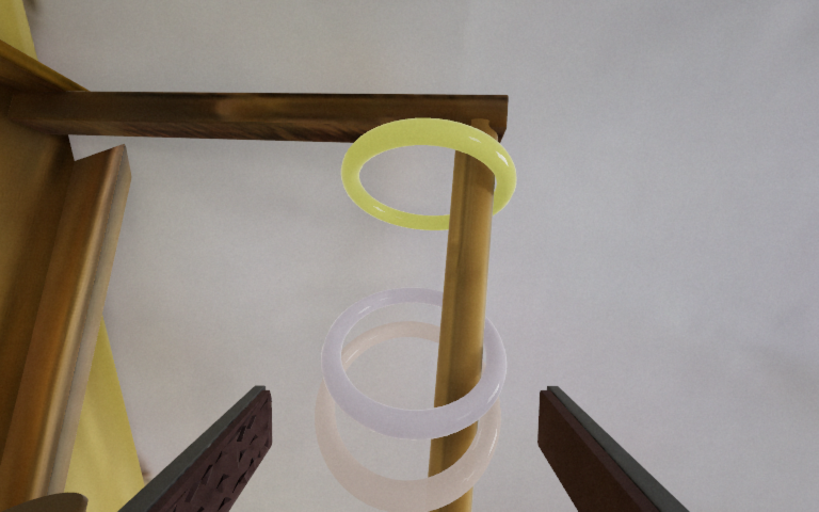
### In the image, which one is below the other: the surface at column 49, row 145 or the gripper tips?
The gripper tips

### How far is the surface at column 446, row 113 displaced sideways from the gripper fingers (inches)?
right 0.6

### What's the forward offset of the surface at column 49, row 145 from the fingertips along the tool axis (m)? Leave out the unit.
0.067

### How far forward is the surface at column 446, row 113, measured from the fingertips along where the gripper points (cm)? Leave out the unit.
3.1

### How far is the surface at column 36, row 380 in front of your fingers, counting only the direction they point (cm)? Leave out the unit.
5.2

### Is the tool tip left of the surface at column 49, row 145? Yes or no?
No

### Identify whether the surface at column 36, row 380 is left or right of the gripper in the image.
left

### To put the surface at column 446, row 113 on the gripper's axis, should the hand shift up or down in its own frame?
up

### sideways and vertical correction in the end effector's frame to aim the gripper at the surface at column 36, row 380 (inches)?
left 7.8 / down 0.7

